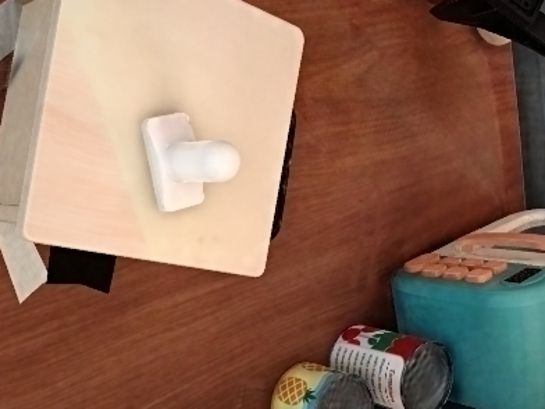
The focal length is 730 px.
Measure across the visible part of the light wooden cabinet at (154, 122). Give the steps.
Physical size ~ 16.1 cm
Endpoints: (5, 98), (286, 145)
Apparent size = sqrt((286 - 5)**2 + (145 - 98)**2) = 285 px
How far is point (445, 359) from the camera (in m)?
0.586
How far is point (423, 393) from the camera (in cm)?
57.3
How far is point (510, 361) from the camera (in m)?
0.554
